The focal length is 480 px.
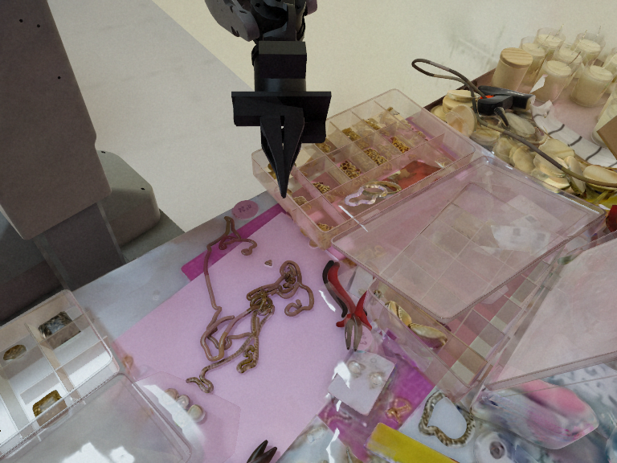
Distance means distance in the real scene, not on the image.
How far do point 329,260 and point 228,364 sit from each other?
7.21 inches

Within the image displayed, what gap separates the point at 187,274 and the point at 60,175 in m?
0.34

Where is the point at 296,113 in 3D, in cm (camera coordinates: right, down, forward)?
(-1.2, -11.9, 48.5)

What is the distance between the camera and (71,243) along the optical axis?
0.89 meters

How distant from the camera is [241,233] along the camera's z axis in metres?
0.64

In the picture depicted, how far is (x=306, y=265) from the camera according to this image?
0.61m

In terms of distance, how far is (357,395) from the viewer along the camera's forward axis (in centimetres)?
49.0

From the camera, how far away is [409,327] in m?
0.53

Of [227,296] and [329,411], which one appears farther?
[227,296]

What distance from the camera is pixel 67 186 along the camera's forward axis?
2.601 feet

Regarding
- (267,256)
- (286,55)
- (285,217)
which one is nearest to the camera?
(286,55)

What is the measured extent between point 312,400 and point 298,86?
33.0 cm

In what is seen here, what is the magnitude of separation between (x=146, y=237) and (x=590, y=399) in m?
1.05

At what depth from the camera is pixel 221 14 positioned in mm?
591

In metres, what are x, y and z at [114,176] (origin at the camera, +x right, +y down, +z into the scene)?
(-0.476, -0.135, 1.177)

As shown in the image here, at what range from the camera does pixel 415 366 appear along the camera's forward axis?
52.8cm

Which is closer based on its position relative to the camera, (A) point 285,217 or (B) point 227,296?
(B) point 227,296
